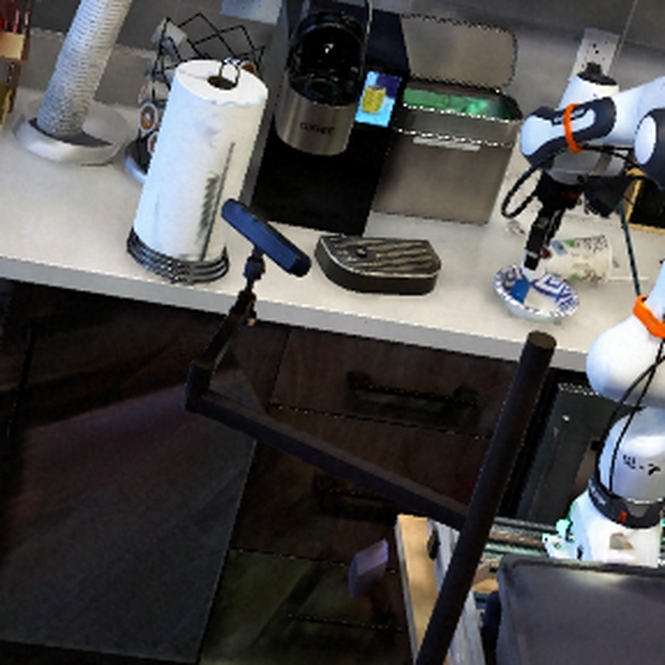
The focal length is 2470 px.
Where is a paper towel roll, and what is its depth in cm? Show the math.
Location: (183, 225)
Edges: (154, 148), (244, 173)
Span in pixels = √((244 - 154)² + (173 - 148)²) = 93 px
True span ≈ 14.4 cm
Depth = focal length · true span / span in pixels = 2470 · 14.4 / 93 = 382.5 cm
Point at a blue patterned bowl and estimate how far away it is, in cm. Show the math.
Location: (553, 289)
Edges: (494, 282), (576, 310)
Span in pixels = √((576 - 494)² + (310 - 282)²) = 87 px
True span ≈ 14.7 cm
Depth = focal length · true span / span in pixels = 2470 · 14.7 / 87 = 417.3 cm
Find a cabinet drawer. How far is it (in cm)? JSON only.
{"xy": [437, 386], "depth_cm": 411.5}
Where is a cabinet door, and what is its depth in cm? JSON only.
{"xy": [137, 476], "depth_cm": 412.2}
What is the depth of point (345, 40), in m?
4.01
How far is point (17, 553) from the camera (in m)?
4.17
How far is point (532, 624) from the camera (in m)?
3.37
